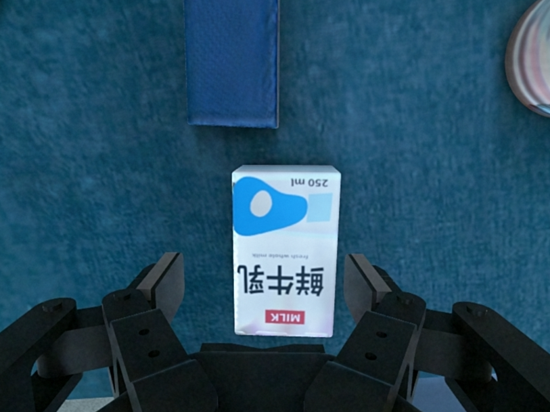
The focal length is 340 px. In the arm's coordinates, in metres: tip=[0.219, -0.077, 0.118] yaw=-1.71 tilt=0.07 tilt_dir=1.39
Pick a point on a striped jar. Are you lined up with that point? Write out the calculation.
Striped jar: at (537, 42)
Where the gripper would land: (270, 235)
Gap right in the picture ≈ 0.145 m
Gap up in the picture ≈ 0.111 m
Picture right, in the arm's axes = (cos(yaw), sin(yaw)) = (cos(-1.71), sin(-1.71)) = (-0.139, -0.990)
Picture up, in the arm's axes = (-sin(yaw), cos(yaw)) = (0.990, -0.139)
Move = gap right × picture right + gap up × picture up = 0.145 × (-0.139, -0.990) + 0.111 × (0.990, -0.139) = (0.090, -0.159) m
Target = tip + move = (0.219, -0.077) + (0.090, -0.159) = (0.309, -0.236) m
Length of the move = √(0.090² + (-0.159)²) = 0.183 m
Lined up (within 0.02 m)? 0.183 ≥ 0.02, so no
